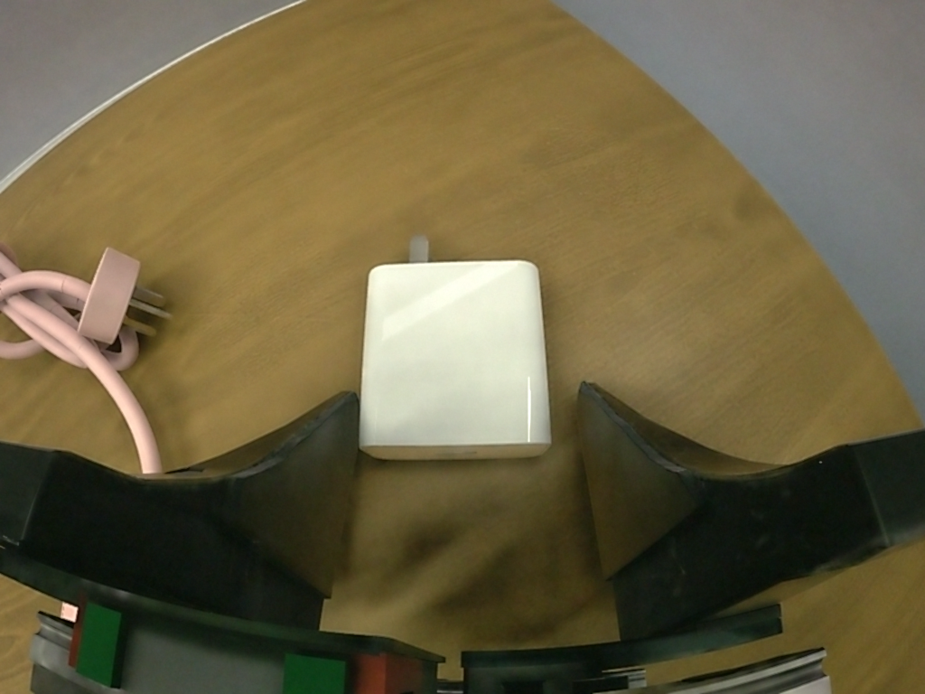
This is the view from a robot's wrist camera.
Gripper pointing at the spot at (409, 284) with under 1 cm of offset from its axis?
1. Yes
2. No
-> 2.
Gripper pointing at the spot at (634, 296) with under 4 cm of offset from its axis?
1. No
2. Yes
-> 1.
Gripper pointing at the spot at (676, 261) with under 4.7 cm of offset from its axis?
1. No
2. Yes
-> 1.
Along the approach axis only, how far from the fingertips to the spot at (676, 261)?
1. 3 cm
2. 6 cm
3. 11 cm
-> 2.
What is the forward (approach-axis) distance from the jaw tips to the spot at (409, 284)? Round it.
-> 2 cm
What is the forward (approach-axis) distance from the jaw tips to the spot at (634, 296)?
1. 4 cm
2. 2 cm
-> 1.
